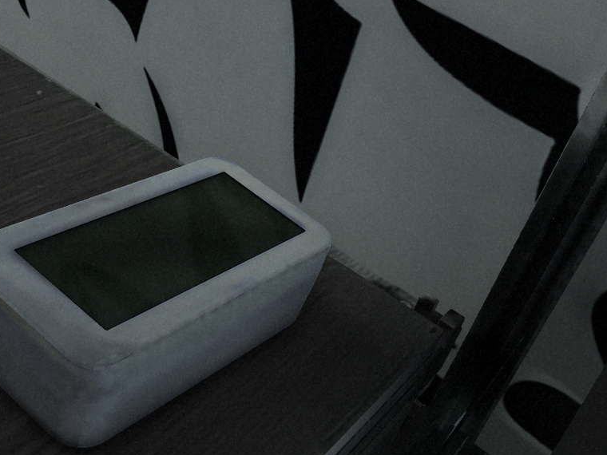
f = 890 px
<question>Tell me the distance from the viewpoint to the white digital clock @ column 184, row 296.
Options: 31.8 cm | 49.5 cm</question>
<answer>31.8 cm</answer>
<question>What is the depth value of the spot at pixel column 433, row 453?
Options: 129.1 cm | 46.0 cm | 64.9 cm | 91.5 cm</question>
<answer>46.0 cm</answer>
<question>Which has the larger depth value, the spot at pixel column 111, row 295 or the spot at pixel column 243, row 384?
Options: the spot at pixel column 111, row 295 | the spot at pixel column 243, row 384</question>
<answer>the spot at pixel column 243, row 384</answer>
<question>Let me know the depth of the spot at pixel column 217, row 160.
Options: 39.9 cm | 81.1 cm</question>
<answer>39.9 cm</answer>
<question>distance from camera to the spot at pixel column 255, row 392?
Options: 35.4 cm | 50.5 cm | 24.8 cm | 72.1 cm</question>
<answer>35.4 cm</answer>
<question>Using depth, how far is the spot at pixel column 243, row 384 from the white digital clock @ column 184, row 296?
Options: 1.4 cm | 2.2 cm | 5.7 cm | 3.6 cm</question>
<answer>5.7 cm</answer>
